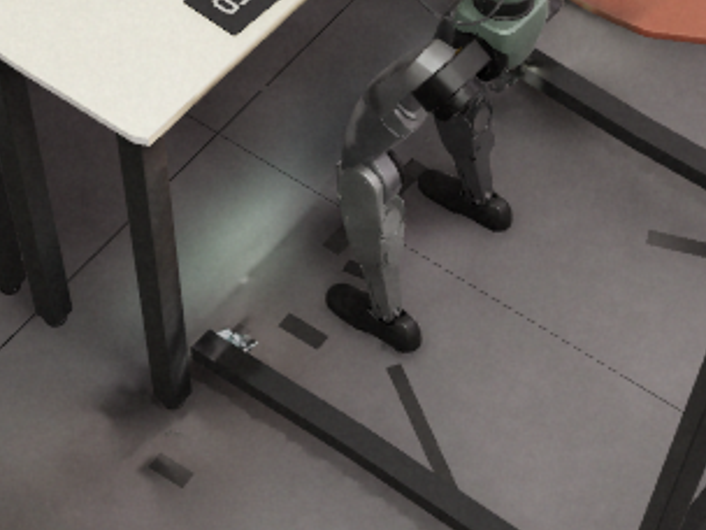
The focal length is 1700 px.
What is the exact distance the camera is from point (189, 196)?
328.5cm

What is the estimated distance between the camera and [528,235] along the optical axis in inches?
128.10

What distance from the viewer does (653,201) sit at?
331.1 centimetres

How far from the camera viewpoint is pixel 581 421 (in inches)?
118.88

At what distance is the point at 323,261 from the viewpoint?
3.205 m

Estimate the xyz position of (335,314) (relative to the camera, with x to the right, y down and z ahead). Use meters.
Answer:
(-0.032, 0.092, 3.127)

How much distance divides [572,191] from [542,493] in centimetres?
66.7

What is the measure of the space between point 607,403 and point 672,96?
747mm

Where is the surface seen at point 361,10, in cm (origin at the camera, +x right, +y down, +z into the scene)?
(1.6, -53.1, 358.1)

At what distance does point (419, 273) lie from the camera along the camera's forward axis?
3.196 meters

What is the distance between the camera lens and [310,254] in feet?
10.542

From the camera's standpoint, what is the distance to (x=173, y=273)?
105.66 inches

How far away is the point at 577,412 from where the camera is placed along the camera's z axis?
303.0cm

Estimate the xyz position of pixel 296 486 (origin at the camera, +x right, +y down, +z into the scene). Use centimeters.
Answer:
(-9.8, 38.4, 292.6)
